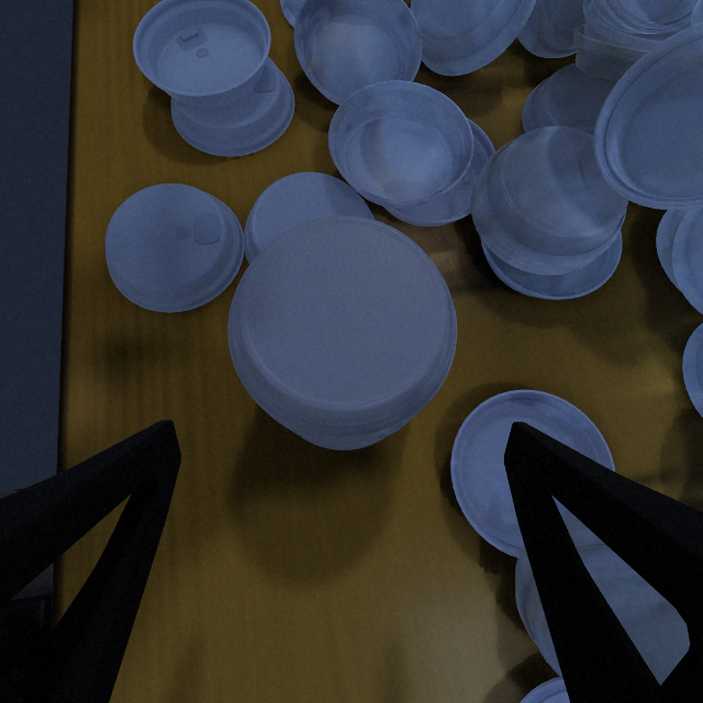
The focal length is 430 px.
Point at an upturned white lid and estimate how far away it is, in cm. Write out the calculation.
Position in the image: (231, 37)
Opposite edges: (134, 53), (269, 53)
Apparent span = 269 - 134 = 135 px
True span: about 8.3 cm
Distance from the camera = focal length * true span / apparent span = 430 * 8.3 / 135 = 26.4 cm
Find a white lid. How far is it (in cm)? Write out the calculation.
Position in the image: (269, 113)
Opposite edges: (182, 137), (293, 91)
Apparent span = sqrt((293 - 182)^2 + (137 - 91)^2) = 120 px
True span: about 8.1 cm
Distance from the camera = focal length * true span / apparent span = 430 * 8.1 / 120 = 29.0 cm
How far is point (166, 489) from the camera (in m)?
0.110
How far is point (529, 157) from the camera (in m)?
0.236
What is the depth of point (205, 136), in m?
0.282
